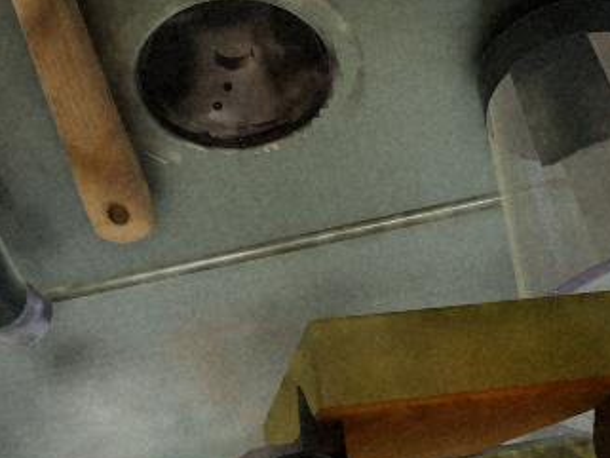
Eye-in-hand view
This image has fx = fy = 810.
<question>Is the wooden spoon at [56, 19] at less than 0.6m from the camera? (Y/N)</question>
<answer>Y</answer>
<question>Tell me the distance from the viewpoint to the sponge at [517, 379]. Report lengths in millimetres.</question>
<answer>141mm</answer>
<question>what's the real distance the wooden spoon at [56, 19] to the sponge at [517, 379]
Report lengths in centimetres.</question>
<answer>22.3cm</answer>
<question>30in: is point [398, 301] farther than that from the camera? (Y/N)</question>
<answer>N</answer>
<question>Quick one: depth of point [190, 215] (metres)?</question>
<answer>0.425m</answer>
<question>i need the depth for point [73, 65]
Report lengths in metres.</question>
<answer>0.312m</answer>
